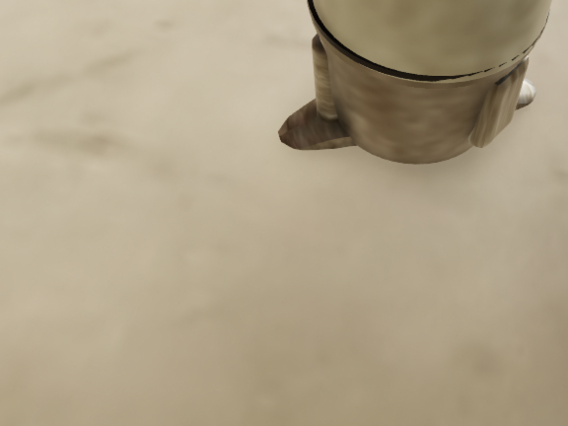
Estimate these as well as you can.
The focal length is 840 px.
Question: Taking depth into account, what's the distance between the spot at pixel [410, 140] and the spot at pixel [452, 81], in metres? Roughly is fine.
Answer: 0.03

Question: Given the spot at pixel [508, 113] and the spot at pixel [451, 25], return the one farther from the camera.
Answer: spot at pixel [508, 113]

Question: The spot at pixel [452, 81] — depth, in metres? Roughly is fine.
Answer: 0.19

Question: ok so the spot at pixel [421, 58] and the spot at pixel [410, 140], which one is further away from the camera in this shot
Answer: spot at pixel [410, 140]

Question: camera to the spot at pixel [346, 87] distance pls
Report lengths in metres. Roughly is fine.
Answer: 0.21

